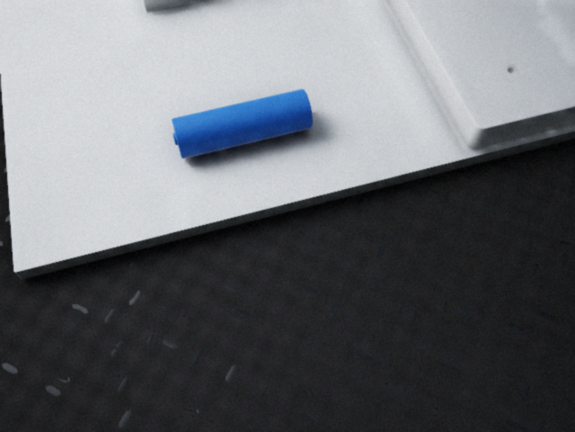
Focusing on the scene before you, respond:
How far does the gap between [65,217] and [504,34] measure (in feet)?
0.593

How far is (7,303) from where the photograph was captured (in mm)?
195

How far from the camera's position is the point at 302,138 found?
0.219 m

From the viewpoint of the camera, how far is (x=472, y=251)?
204 mm

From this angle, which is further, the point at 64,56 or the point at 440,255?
the point at 64,56

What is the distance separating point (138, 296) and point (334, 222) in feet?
0.241

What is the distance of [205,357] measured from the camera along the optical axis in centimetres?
18.6

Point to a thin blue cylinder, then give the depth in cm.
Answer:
[256,127], 20.7 cm

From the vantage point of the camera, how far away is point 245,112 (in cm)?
20.7

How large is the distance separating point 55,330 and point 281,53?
13.9cm

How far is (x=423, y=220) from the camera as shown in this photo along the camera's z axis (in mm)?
210

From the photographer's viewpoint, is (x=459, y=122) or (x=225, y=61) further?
(x=225, y=61)

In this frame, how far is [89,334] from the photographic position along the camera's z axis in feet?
0.622

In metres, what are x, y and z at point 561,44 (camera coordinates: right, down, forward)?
(0.107, -0.067, 0.225)

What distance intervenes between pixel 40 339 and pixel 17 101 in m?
0.098

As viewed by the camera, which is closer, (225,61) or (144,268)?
(144,268)

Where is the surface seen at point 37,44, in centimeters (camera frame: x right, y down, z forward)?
(-10.6, -7.2, 24.3)

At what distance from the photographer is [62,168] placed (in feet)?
0.697
